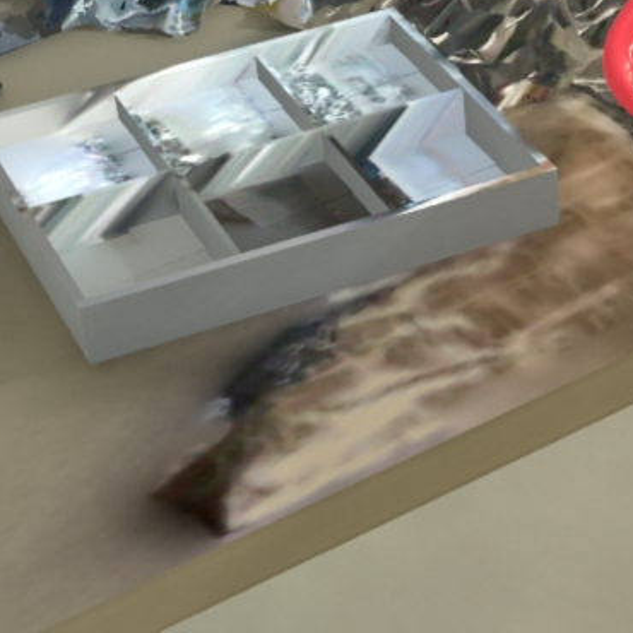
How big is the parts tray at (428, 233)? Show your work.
True size ~ 22.0 cm
Opposite edges: (19, 245), (490, 104)
Size in the image = sqrt((490 - 19)**2 + (245 - 104)**2) = 492 px
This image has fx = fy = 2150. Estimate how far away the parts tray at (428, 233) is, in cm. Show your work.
Distance = focal length * true size / size in the image = 2150 * 22.0 / 492 = 96.1 cm
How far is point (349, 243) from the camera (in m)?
0.901
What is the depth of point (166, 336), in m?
0.892
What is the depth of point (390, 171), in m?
0.968
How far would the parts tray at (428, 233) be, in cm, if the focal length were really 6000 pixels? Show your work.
Distance = focal length * true size / size in the image = 6000 * 22.0 / 492 = 268.3 cm
